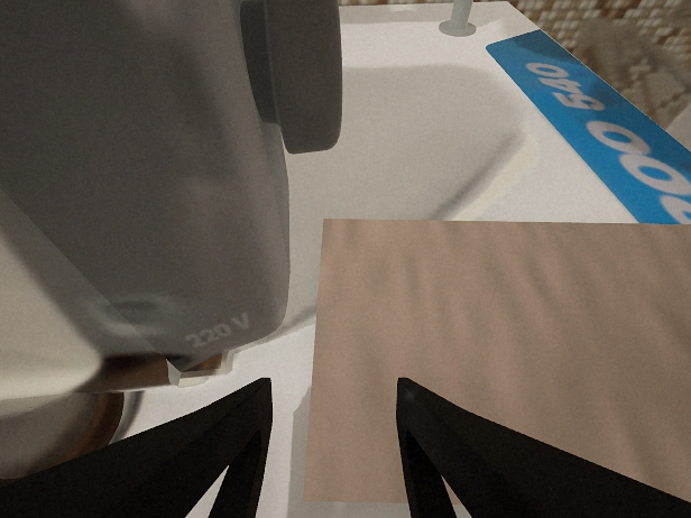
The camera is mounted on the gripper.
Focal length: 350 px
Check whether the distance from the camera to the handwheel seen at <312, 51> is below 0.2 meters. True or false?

true

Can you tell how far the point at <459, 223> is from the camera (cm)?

Around 16.8 centimeters.

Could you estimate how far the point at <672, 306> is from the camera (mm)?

139 millimeters or so.

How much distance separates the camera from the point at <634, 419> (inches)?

I'd say 4.4 inches.

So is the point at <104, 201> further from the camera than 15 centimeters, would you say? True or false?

false

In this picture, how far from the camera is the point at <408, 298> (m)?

Roughly 0.139 meters.

